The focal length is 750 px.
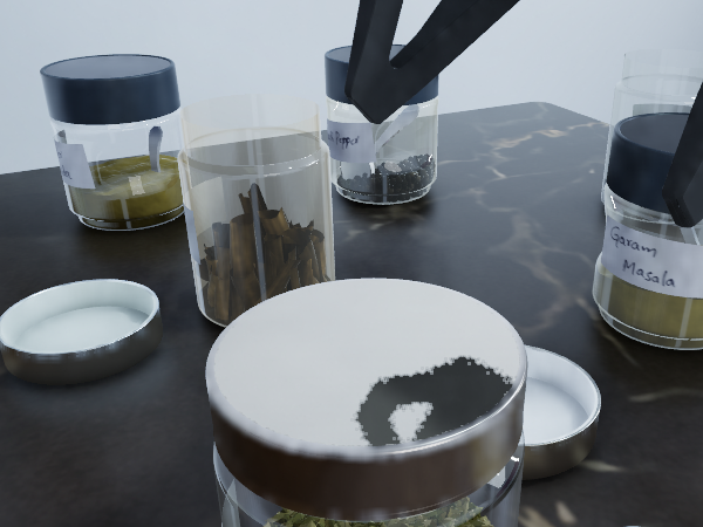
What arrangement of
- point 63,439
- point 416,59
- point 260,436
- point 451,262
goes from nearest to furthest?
point 260,436, point 416,59, point 63,439, point 451,262

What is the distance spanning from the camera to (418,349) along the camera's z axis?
0.181 meters

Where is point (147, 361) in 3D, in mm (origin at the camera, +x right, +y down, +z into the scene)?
(-103, 50, 392)

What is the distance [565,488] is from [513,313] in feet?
0.469

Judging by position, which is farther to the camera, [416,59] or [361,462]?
[416,59]

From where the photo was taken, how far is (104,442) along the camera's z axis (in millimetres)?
335

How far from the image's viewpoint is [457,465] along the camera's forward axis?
155 millimetres

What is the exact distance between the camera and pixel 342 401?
0.537ft

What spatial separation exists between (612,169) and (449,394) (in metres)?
0.253

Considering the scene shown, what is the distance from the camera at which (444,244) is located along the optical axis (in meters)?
0.511

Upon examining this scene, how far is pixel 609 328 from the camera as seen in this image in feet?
1.324

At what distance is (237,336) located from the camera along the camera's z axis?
0.622ft

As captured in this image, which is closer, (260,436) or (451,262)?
(260,436)

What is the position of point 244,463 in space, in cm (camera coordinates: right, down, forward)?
(-2.3, 4.3, 16.3)

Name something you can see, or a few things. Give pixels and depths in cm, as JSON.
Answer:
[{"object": "cinnamon jar", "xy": [234, 164], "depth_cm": 37.5}, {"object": "garam masala jar", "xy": [702, 295], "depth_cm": 35.9}]

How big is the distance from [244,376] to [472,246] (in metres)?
0.351

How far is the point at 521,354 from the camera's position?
178mm

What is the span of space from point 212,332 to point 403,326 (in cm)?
24.2
